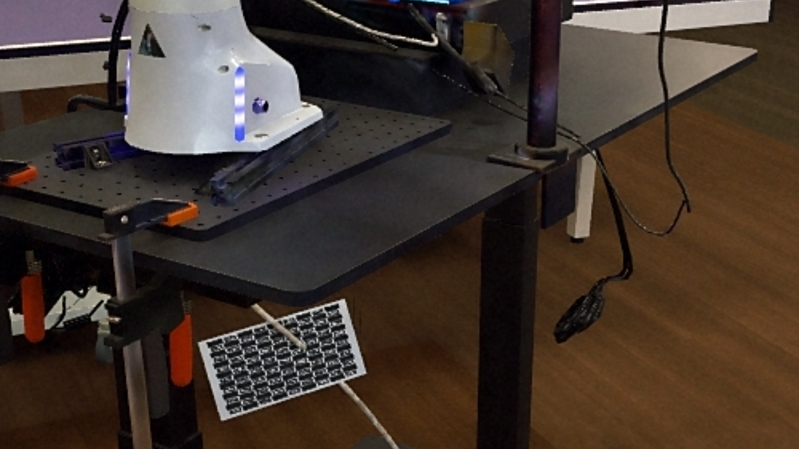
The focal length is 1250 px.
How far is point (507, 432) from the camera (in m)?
2.12
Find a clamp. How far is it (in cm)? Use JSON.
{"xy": [147, 321], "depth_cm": 116.5}
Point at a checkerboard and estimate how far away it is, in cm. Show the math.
Pixel: (251, 381)
Edge pixels: (209, 381), (356, 337)
Apparent span = sqrt((356 - 209)**2 + (381 - 337)**2) = 153 px
True span ~ 22.6 cm
Depth = focal length * true span / apparent span = 1250 * 22.6 / 153 = 184.6 cm
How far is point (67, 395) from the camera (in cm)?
256.9
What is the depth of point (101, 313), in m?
2.69
